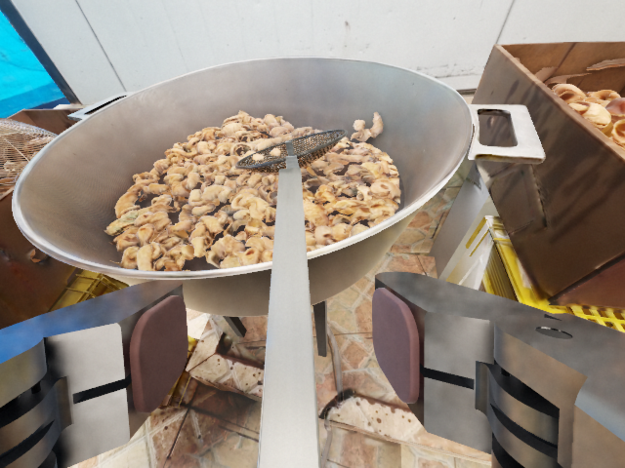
Need depth of the long grey metal utensil located at (289, 302) from the camera. Measure in cm. Reply in plain English. Answer: Close to 12.5 centimetres.
Find the distance between point (532, 192) and the camera. Measure in cm. Reply in plain English. Answer: Somewhere near 39.7 centimetres.
Tell me if point (541, 133) is beyond 70 centimetres from the camera. (yes/no) Answer: No
Okay, point (498, 270) versus point (173, 370): which one's closer to the camera? Reply in plain English. Answer: The closer one is point (173, 370).
In three-dimensional space, how far apart are point (498, 270) and the long grey metal utensil located at (289, 302), in cm? Reply in plain English. Answer: About 43.6 centimetres apart.
Say the depth of point (167, 355). Measure in cm. Reply in plain English. Answer: I'd estimate 7.7 centimetres.
